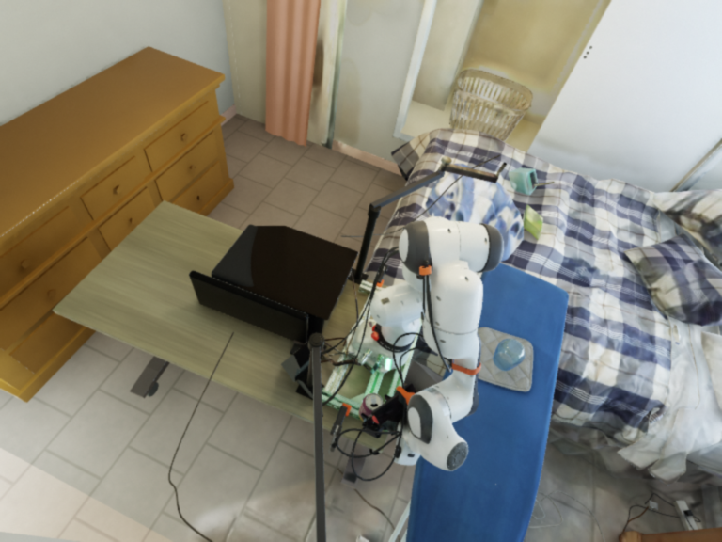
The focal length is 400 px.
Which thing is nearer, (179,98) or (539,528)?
(539,528)

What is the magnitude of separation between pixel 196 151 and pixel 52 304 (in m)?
1.11

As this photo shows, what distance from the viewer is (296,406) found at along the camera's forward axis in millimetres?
1291

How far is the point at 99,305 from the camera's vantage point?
4.603 ft

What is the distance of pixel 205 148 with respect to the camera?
2444 mm

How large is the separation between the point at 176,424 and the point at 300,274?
1.17m

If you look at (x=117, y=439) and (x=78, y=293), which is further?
(x=117, y=439)

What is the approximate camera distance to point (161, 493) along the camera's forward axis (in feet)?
5.82

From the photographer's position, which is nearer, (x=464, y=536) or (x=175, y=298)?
(x=464, y=536)

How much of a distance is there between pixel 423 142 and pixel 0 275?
2204 mm

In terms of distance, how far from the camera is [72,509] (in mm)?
1695

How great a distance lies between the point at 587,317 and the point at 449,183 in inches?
36.55

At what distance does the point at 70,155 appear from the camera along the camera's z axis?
5.682ft

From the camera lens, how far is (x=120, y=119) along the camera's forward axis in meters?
1.92

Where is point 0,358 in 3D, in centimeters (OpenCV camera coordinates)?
(-153.3, 37.0, 169.6)

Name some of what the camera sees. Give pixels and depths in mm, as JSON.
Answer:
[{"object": "computer", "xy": [298, 288], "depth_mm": 1337}, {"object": "teal cup", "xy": [520, 182], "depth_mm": 2201}, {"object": "clear glass cup", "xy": [509, 355], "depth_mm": 1282}, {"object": "green box", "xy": [533, 226], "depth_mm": 1955}, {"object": "plaid pillow", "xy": [691, 292], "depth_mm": 1823}]

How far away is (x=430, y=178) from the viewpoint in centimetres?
140.5

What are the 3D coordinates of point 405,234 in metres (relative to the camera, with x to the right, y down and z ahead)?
(0.091, -0.074, 0.812)
